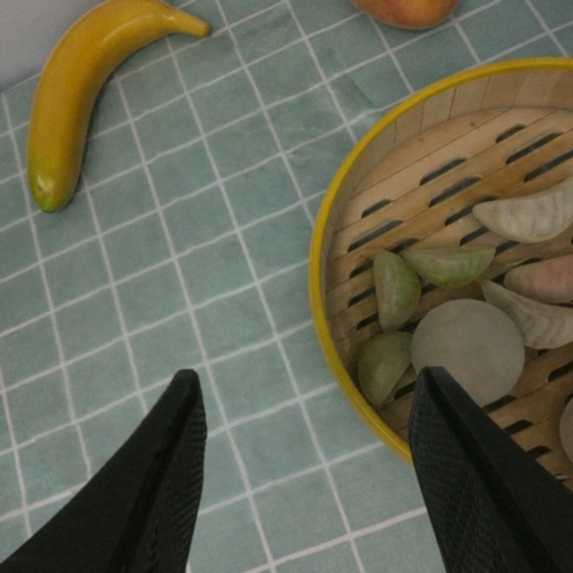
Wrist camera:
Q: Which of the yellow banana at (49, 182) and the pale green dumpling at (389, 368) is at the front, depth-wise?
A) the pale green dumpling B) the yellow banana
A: A)
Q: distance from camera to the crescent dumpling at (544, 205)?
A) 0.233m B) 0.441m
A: A)
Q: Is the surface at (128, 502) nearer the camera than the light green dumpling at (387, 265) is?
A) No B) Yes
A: B)
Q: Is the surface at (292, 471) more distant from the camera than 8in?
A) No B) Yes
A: B)
